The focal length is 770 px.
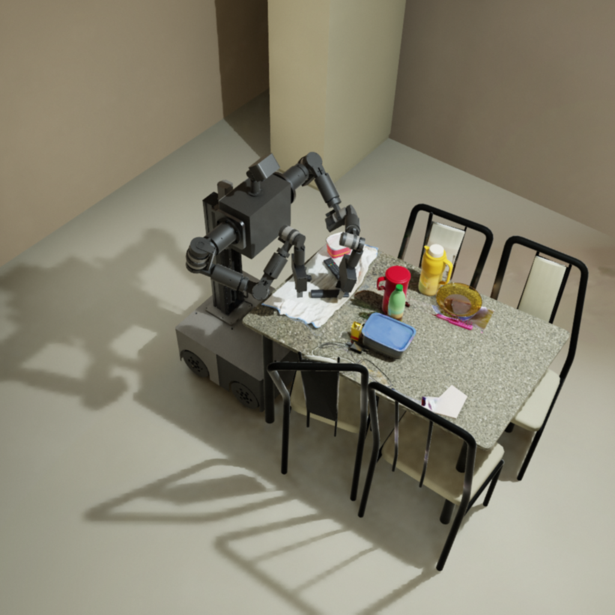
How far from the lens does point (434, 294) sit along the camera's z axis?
3535 mm

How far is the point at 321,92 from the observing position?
4669mm

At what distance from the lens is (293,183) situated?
3.484 meters

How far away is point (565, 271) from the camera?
3372 millimetres

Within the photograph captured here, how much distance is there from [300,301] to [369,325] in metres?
0.364

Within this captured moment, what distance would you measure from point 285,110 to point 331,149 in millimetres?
390

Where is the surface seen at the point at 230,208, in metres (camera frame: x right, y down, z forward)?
(-0.325, -0.419, 3.259)

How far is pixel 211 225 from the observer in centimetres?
362.0

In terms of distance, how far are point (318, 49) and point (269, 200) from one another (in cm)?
160.1

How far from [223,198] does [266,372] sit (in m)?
0.870

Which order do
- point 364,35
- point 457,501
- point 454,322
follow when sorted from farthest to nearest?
point 364,35 → point 454,322 → point 457,501

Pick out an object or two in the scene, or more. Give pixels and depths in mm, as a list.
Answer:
- amber glass bowl (453, 295): 3533 mm
- blue lidded box (387, 326): 3312 mm
- green bottle (397, 301): 3262 mm
- yellow flask (436, 270): 3408 mm

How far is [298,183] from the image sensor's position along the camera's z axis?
351.1 cm

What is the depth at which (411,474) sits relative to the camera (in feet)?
10.761

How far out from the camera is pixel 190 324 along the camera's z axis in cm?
399.8

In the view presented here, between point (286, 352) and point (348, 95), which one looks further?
point (348, 95)

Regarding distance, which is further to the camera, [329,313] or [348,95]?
[348,95]

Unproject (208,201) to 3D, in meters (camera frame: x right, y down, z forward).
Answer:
(-0.454, -0.487, 3.532)
